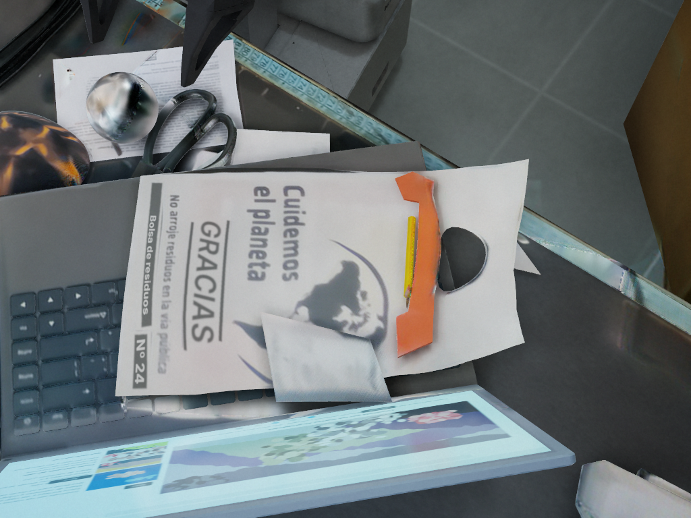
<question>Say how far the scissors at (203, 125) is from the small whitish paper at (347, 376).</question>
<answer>25.7 centimeters.</answer>
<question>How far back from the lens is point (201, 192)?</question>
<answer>75.1 centimeters.</answer>
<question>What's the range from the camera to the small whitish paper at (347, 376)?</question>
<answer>67.8 centimeters.</answer>
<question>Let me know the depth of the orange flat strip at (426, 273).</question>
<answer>71.7 centimeters.</answer>
